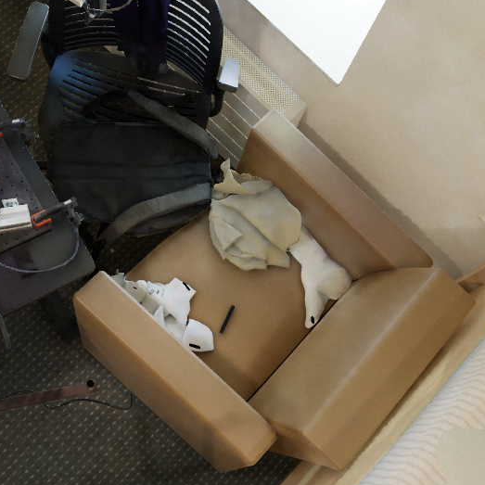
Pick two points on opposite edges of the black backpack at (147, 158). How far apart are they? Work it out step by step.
Real span ≈ 48.5 cm
Endpoints: (52, 186), (214, 139)
Span in the image = sqrt((214 - 52)^2 + (186 - 139)^2) = 169 px
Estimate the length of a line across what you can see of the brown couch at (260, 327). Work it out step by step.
Real span ≈ 85.9 cm
Endpoints: (167, 425), (378, 206)
Span in the image = sqrt((378 - 167)^2 + (425 - 206)^2) = 304 px
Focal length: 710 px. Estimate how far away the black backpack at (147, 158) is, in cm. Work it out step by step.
Distance from the camera = focal length * real span / span in the image = 710 * 48.5 / 169 = 203.8 cm
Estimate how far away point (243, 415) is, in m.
1.757
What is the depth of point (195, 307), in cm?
203.4
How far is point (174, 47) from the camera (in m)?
1.995
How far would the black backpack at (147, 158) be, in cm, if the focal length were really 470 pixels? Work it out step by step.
Distance from the camera = focal length * real span / span in the image = 470 * 48.5 / 169 = 134.9 cm
